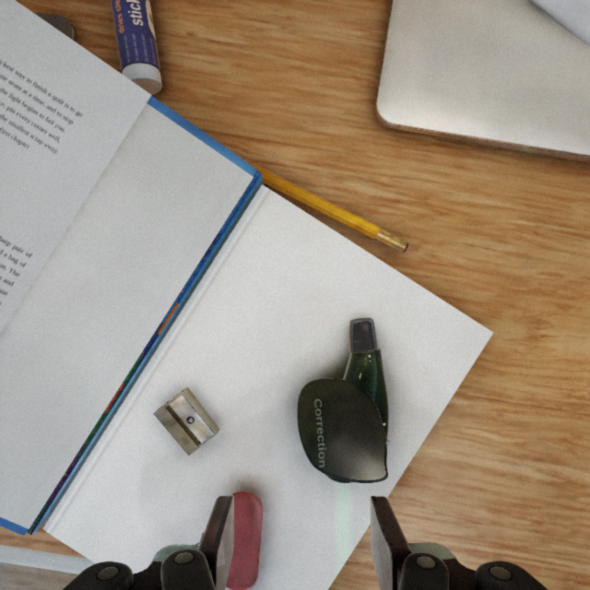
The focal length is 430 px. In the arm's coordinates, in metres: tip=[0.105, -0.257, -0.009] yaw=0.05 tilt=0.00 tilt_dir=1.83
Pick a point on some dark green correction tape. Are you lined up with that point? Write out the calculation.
Dark green correction tape: at (343, 412)
Spot straight below the gripper: (300, 448)
Gap right in the image ≈ 0.021 m
Gap up in the image ≈ 0.025 m
Image right, in the arm's axes = (cos(yaw), sin(yaw)) = (cos(0.05), sin(0.05)) = (0.999, 0.050)
Image up, in the arm's axes = (-sin(yaw), cos(yaw)) = (-0.050, 0.999)
Move = gap right · image right + gap up · image up = 0.021 · (0.999, 0.050) + 0.025 · (-0.050, 0.999) = (0.020, 0.026) m
New position = tip + move = (0.105, -0.257) + (0.020, 0.026) = (0.125, -0.231) m
Distance to move = √(0.020² + 0.026²) = 0.033 m
Lined up (within 0.02 m)? 0.033 ≥ 0.02, so no
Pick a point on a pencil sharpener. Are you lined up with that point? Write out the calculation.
Pencil sharpener: at (185, 431)
Spot straight below the gripper: (300, 448)
Gap right in the image ≈ -0.060 m
Gap up in the image ≈ 0.012 m
Image right, in the arm's axes = (cos(yaw), sin(yaw)) = (cos(0.05), sin(0.05)) = (0.999, 0.050)
Image up, in the arm's axes = (-sin(yaw), cos(yaw)) = (-0.050, 0.999)
Move = gap right · image right + gap up · image up = -0.060 · (0.999, 0.050) + 0.012 · (-0.050, 0.999) = (-0.061, 0.009) m
New position = tip + move = (0.105, -0.257) + (-0.061, 0.009) = (0.044, -0.248) m
Distance to move = √((-0.061)² + 0.009²) = 0.062 m
Lined up (within 0.02 m)? 0.062 ≥ 0.02, so no
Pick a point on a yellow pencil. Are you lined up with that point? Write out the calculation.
Yellow pencil: at (341, 215)
Spot straight below the gripper: (300, 448)
Gap right in the image ≈ 0.025 m
Gap up in the image ≈ 0.132 m
Image right, in the arm's axes = (cos(yaw), sin(yaw)) = (cos(0.05), sin(0.05)) = (0.999, 0.050)
Image up, in the arm's axes = (-sin(yaw), cos(yaw)) = (-0.050, 0.999)
Move = gap right · image right + gap up · image up = 0.025 · (0.999, 0.050) + 0.132 · (-0.050, 0.999) = (0.018, 0.133) m
New position = tip + move = (0.105, -0.257) + (0.018, 0.133) = (0.123, -0.124) m
Distance to move = √(0.018² + 0.133²) = 0.134 m
Lined up (within 0.02 m)? 0.134 ≥ 0.02, so no
